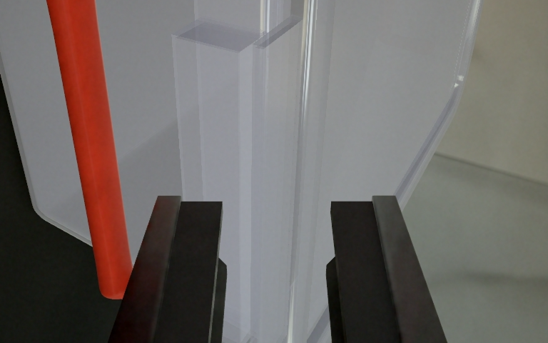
Is the spot at pixel <523, 35> found on the right side of the jaws from the camera's view? True or false?
True
whats the distance to the spot at pixel <500, 103> from the gripper fingers
Tell me briefly.
roughly 37 centimetres
left shift needed to align gripper with the spot at pixel <513, 109>? True or false?
False
